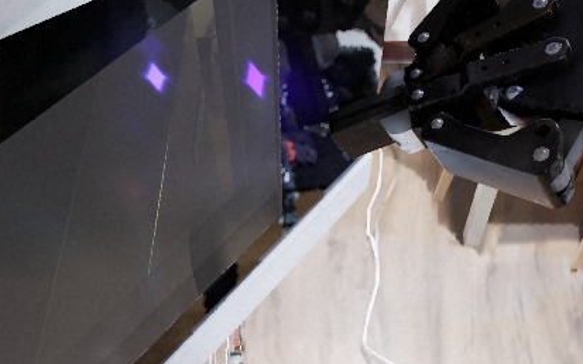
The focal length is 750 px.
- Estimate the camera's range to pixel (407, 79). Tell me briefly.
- About 31.6cm from the camera.
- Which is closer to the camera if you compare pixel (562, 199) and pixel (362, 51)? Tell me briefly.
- Closer: pixel (562, 199)
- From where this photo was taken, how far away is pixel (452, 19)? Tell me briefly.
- About 32.4cm from the camera.
